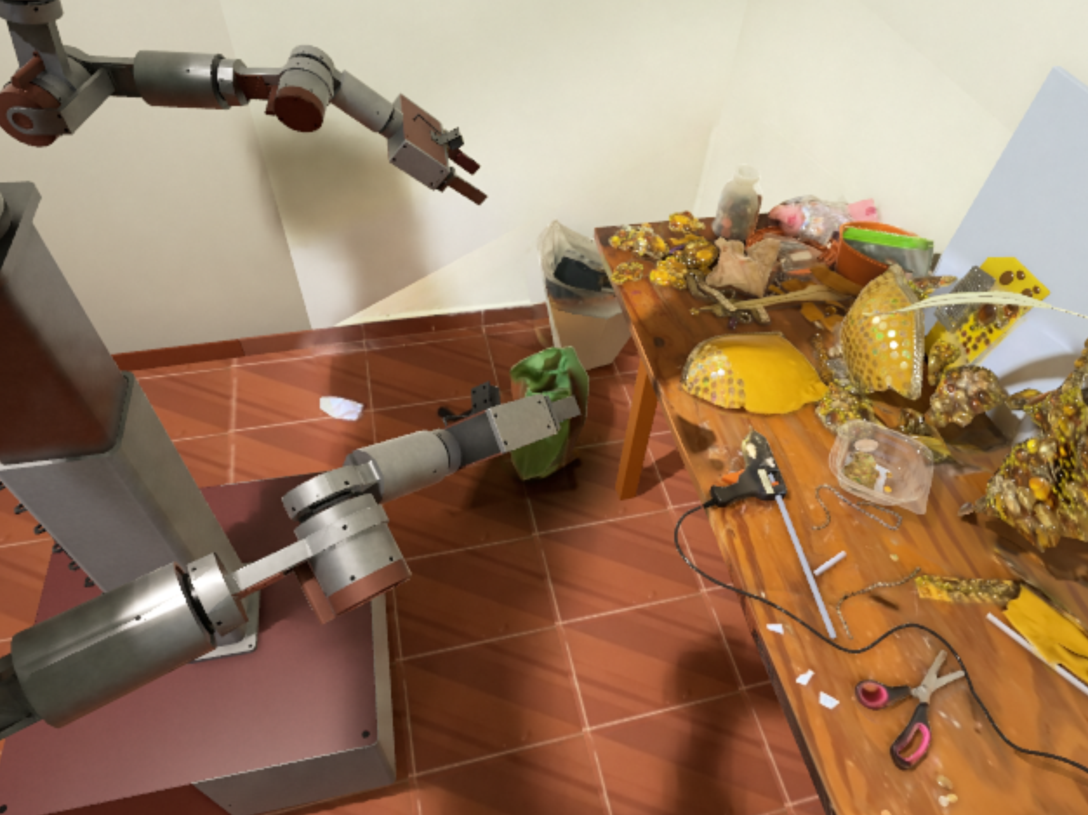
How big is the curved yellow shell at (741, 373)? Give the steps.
Real span ~ 21.7 cm
Opposite edges: (681, 373), (816, 373)
Apparent span = 816 - 681 = 135 px
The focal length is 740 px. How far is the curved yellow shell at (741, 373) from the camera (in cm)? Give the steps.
Distance from the camera = focal length * real span / apparent span = 740 * 21.7 / 135 = 118.9 cm
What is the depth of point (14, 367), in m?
0.767
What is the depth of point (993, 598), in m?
0.935
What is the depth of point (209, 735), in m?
1.221
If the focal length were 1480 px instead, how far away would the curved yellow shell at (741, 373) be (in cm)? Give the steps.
Distance from the camera = focal length * real span / apparent span = 1480 * 21.7 / 135 = 237.9 cm
